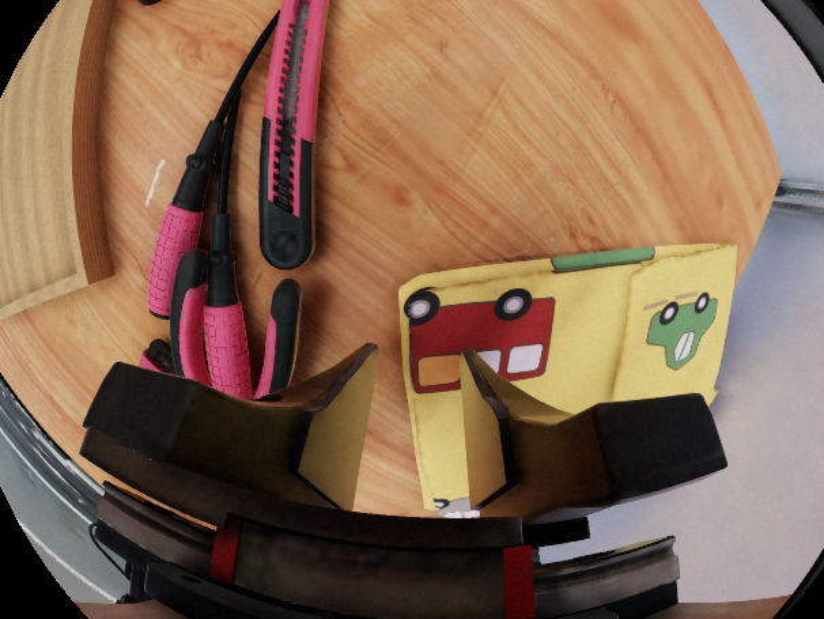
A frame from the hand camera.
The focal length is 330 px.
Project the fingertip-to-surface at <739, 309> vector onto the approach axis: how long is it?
8.6 centimeters
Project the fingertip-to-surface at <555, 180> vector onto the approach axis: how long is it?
7.3 centimeters
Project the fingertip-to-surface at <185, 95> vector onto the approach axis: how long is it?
6.7 centimeters
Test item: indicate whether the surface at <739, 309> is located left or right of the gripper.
right
